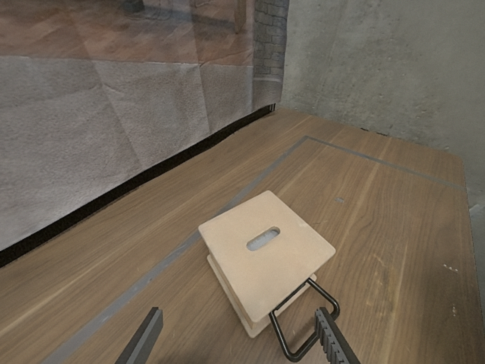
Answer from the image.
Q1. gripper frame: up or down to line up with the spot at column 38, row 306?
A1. Down.

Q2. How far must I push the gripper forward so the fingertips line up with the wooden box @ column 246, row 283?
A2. 10.8 centimetres.

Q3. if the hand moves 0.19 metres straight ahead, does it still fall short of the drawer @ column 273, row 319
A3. No.

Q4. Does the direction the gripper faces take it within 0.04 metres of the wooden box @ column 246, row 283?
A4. No.

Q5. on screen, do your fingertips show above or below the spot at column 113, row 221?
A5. Below.

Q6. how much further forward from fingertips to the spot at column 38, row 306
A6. 17.3 centimetres.

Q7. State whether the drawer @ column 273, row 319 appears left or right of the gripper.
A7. Right.

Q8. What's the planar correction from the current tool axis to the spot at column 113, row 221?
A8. Left 30.1 centimetres, down 4.2 centimetres.

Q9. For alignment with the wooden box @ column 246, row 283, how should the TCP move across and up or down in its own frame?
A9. Right 0.7 centimetres, down 5.5 centimetres.

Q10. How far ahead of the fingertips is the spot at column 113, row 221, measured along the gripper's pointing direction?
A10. 31.0 centimetres.

